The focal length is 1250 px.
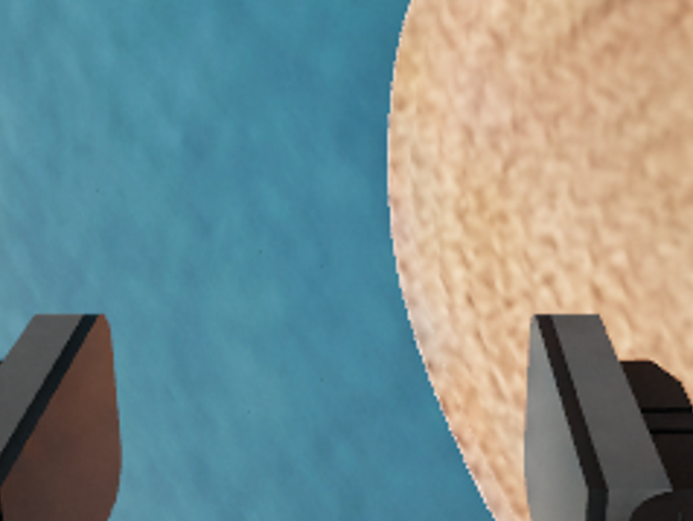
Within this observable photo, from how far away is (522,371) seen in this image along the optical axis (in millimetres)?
210

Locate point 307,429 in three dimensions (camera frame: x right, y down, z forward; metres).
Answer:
(-0.009, 0.039, 0.287)

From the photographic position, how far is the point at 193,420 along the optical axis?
0.334 metres

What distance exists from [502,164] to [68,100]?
0.563 ft

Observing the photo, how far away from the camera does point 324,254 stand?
0.260 m

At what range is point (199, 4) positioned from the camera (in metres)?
0.270

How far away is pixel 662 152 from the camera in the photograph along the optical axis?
0.565ft

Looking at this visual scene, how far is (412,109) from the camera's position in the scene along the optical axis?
0.214 meters

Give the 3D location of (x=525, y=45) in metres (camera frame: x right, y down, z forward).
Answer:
(0.027, -0.032, 0.187)

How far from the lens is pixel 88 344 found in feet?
0.410

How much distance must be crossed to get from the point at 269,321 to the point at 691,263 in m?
0.131

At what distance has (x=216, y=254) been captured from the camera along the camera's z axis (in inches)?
11.68

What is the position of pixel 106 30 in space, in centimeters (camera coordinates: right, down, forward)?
(-5.8, -5.6, 30.7)

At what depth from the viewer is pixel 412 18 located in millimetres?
206
